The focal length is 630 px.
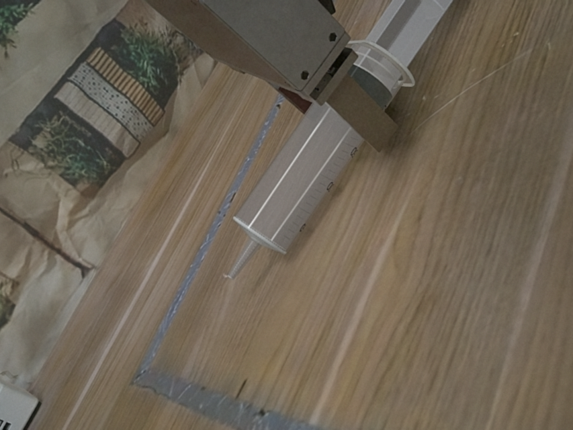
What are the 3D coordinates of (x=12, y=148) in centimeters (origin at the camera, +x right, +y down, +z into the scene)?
(-32.4, -7.8, 74.5)

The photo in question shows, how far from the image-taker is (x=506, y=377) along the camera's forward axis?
0.27 meters

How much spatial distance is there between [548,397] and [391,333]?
0.10 m

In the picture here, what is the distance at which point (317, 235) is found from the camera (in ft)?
1.49

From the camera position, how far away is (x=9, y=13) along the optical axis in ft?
2.47

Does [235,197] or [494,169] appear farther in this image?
[235,197]

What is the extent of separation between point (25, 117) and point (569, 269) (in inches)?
26.27

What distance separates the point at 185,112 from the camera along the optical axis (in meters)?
0.91

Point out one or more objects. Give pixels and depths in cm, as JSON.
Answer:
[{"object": "clear syringe", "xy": [305, 160], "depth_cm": 44.4}]

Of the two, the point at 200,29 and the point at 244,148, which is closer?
the point at 200,29

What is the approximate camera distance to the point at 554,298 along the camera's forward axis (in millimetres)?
277

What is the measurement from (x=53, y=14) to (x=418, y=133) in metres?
0.55

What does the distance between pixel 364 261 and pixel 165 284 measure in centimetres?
27.8

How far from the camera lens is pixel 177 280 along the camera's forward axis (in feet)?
1.96

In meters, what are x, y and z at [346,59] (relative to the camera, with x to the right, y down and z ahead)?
(0.036, -0.092, 0.370)

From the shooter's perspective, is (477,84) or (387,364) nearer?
(387,364)

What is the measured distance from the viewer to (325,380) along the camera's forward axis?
1.183ft

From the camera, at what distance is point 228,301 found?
1.641 feet
